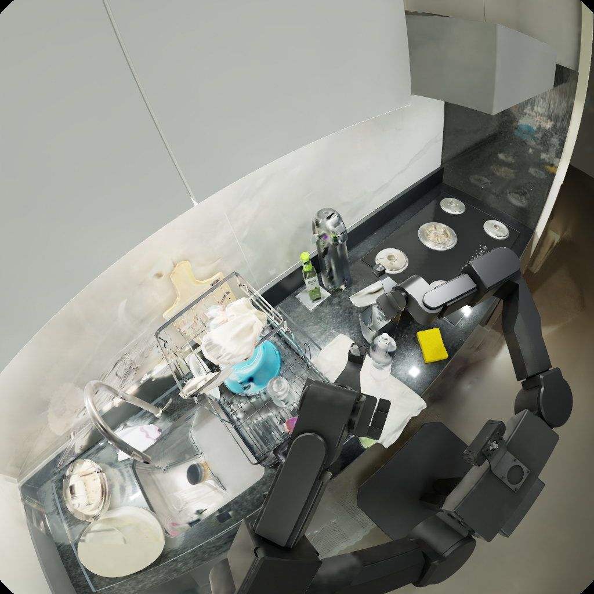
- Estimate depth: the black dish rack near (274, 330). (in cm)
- 62.2 cm.
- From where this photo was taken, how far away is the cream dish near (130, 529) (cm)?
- 59.7 cm.
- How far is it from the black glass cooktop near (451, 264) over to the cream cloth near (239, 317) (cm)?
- 83.9 cm.
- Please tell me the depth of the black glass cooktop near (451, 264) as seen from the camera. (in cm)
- 100.2 cm.
